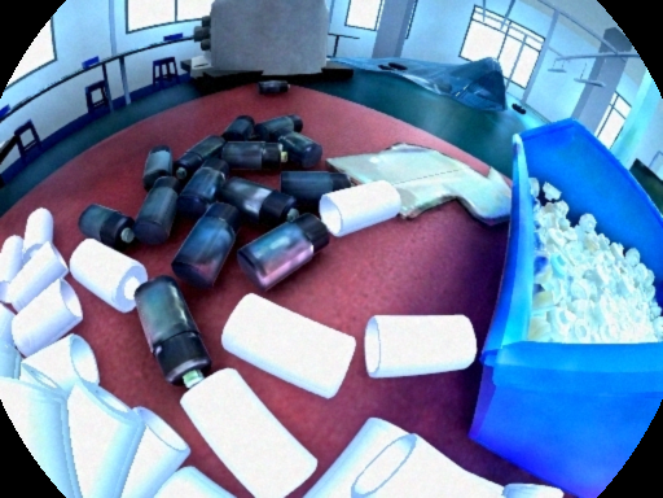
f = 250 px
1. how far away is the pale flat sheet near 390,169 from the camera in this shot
108 millimetres.
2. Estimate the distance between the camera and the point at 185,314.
47 millimetres.
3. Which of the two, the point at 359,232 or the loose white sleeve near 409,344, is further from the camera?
The point at 359,232.
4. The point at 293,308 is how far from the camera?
62 millimetres.
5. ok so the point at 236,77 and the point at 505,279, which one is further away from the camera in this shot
The point at 236,77.
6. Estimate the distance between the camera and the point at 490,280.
78 millimetres.
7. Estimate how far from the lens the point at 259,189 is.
73 millimetres.
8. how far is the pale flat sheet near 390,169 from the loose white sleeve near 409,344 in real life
83 millimetres.
